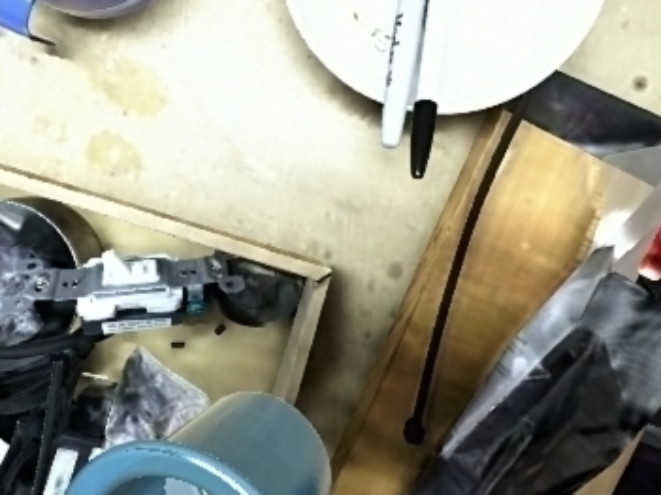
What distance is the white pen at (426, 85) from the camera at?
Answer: 18.7 centimetres
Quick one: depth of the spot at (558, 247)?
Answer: 24.5 centimetres
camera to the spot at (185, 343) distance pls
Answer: 25.5 centimetres
